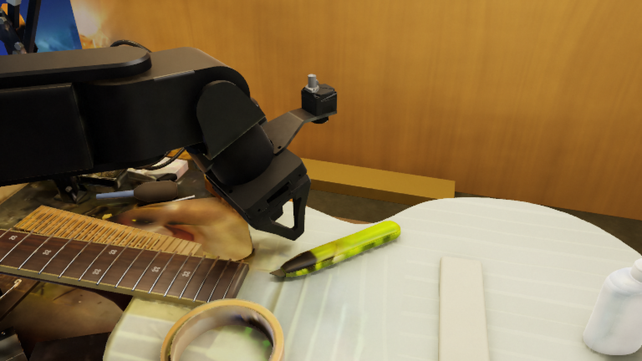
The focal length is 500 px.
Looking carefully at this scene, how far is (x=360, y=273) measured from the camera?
48.3cm

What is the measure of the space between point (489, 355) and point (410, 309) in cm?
7.6

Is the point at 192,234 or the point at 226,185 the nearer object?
the point at 226,185

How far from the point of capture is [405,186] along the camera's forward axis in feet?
2.566

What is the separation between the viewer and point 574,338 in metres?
0.419

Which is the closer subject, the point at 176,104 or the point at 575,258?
the point at 176,104

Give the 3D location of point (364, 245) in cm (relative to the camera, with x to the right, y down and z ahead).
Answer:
(4.4, 6.4, 50.0)

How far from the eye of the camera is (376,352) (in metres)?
0.408

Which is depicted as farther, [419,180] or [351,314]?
[419,180]

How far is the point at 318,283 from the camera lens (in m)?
0.472

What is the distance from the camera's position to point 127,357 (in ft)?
1.327

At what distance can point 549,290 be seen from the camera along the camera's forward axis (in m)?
0.464

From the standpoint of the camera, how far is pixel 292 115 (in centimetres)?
46.4

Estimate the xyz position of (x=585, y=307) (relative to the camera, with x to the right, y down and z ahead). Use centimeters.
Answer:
(23.5, 11.3, 44.6)

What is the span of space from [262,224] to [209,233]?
0.278 metres

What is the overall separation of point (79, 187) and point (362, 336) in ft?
1.871

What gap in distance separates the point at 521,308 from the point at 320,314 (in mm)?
178
